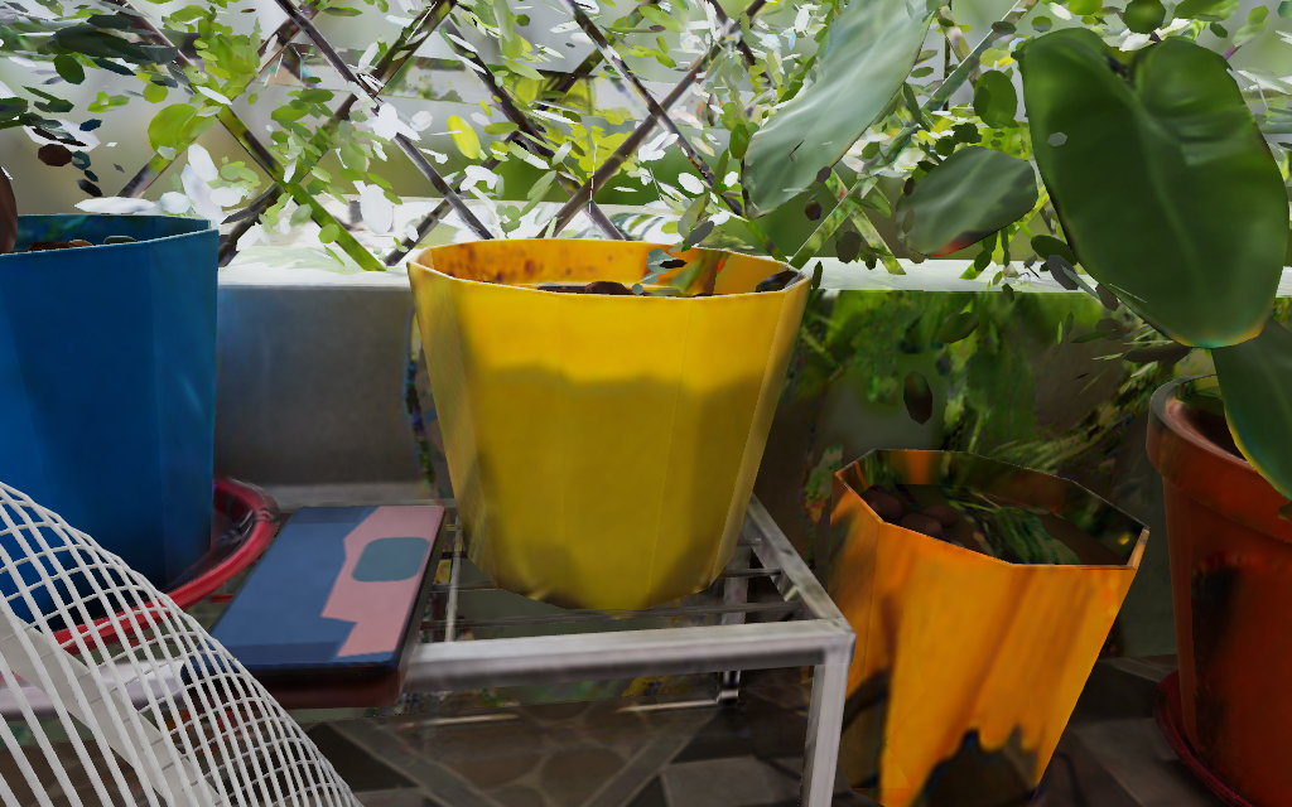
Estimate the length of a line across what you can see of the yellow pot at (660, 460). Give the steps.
Real size ≈ 16.8 cm
Edges: (439, 424), (771, 424)
Size in pixels = 771 - 439 = 332 px
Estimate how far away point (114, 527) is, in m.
0.36
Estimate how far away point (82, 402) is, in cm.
33.4
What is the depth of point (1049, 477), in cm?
55.2
